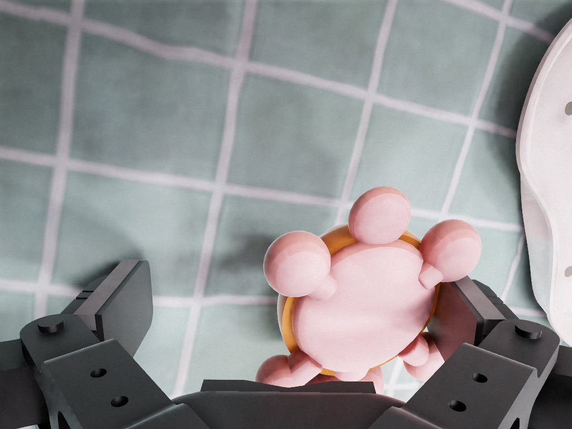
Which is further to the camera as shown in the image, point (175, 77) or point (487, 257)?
point (487, 257)

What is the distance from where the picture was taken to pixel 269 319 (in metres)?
0.174

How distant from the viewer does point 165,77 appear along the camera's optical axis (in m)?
0.138

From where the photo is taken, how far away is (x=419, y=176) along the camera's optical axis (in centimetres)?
18.1

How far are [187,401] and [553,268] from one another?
17.8 centimetres

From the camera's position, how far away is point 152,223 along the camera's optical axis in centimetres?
14.6

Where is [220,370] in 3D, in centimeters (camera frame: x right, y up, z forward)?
(-2.4, -5.6, 17.1)

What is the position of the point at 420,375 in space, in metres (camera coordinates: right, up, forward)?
(0.040, -0.048, 0.141)

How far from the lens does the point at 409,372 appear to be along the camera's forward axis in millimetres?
144

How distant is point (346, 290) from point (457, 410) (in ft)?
0.159

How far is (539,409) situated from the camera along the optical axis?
0.097 meters

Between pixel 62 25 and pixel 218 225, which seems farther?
pixel 218 225

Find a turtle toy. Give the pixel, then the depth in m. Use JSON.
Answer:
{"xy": [385, 279], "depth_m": 0.118}

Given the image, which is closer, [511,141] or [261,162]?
[261,162]

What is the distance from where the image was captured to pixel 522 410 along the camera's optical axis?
0.077m

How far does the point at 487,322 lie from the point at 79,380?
0.278ft

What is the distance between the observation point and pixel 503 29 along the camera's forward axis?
0.176m

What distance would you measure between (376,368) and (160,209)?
8.4 cm
